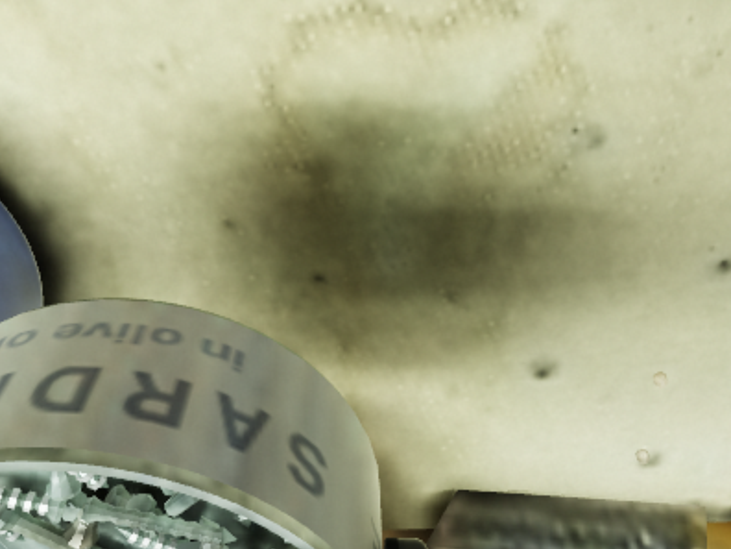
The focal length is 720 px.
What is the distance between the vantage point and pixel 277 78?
0.571ft

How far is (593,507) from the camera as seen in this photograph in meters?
0.247

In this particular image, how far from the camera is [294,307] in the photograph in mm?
209

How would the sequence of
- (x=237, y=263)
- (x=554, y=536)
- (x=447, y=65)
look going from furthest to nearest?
(x=554, y=536), (x=237, y=263), (x=447, y=65)

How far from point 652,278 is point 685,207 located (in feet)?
0.073

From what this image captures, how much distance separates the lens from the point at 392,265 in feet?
0.662

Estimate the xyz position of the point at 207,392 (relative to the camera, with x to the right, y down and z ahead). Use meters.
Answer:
(-0.021, 0.016, 0.096)

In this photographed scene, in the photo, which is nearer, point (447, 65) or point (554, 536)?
point (447, 65)

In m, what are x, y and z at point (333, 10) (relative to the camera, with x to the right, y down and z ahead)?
(-0.008, -0.061, 0.166)

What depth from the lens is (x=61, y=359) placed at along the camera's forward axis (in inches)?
3.77

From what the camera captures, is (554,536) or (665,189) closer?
(665,189)

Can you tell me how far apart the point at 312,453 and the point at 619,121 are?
124mm

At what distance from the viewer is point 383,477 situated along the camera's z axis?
0.803ft

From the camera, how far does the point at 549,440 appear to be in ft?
0.776

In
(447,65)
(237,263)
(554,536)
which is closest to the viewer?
(447,65)

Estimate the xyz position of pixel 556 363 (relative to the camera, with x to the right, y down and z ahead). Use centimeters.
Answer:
(5.7, 2.6, 22.0)

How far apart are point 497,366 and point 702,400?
6.6cm

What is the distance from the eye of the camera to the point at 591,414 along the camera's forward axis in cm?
23.1

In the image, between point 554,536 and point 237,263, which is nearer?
point 237,263

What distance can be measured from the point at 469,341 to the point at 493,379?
0.67 inches

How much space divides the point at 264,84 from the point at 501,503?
0.157 metres

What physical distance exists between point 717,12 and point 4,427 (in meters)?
0.168

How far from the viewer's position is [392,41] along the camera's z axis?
170 mm
